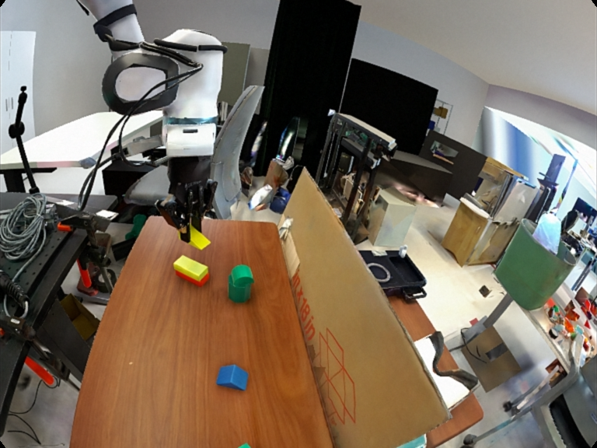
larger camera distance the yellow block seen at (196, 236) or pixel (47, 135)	pixel (47, 135)
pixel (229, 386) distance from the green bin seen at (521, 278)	1119 mm
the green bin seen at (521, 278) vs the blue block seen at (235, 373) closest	the blue block
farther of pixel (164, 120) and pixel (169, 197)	pixel (169, 197)
